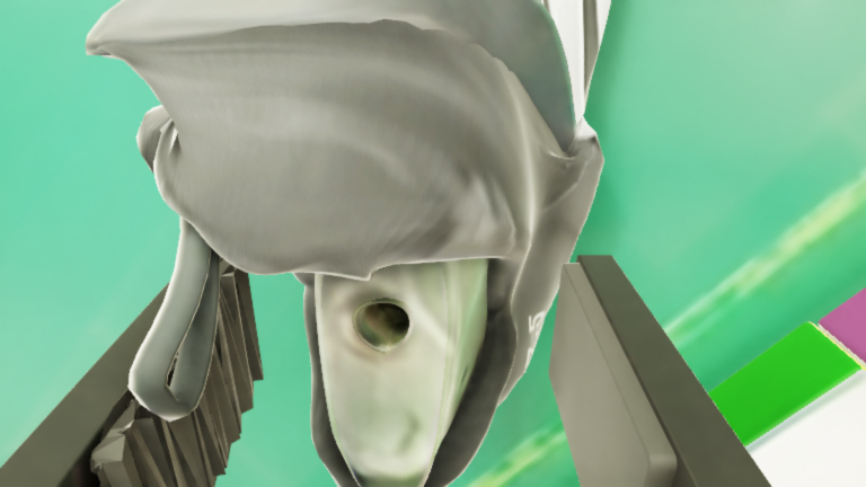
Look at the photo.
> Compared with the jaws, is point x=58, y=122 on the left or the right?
left
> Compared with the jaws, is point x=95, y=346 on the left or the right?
left
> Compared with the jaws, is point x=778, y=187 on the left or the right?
right
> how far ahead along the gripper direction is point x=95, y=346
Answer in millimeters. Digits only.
98
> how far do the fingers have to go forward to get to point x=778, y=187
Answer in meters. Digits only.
0.066
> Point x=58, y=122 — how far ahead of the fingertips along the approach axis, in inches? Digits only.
4.6
